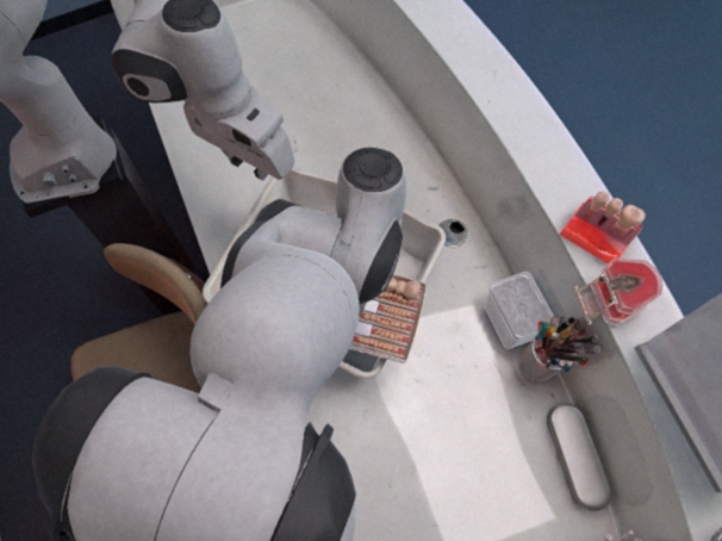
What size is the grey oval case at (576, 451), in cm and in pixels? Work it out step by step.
Physical size ≈ 17.5 cm
Edges: (561, 404), (597, 511)
Size in pixels = √((597 − 561)² + (511 − 404)²) = 113 px
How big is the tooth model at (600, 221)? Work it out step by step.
Physical size ≈ 8.6 cm
Edges: (578, 208), (632, 241)
Size in pixels = √((632 − 578)² + (241 − 208)²) = 63 px
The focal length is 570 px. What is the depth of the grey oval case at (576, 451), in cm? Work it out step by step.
Distance = focal length × physical size ÷ size in pixels = 570 × 17.5 ÷ 113 = 88.3 cm
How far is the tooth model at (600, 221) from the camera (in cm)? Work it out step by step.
Distance = focal length × physical size ÷ size in pixels = 570 × 8.6 ÷ 63 = 77.8 cm
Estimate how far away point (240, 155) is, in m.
0.908
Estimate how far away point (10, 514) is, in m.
1.736
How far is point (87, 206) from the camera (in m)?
1.239
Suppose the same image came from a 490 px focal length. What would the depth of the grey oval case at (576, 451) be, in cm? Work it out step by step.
Distance = focal length × physical size ÷ size in pixels = 490 × 17.5 ÷ 113 = 75.9 cm
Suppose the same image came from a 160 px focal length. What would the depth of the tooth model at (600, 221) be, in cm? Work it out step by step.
Distance = focal length × physical size ÷ size in pixels = 160 × 8.6 ÷ 63 = 21.8 cm
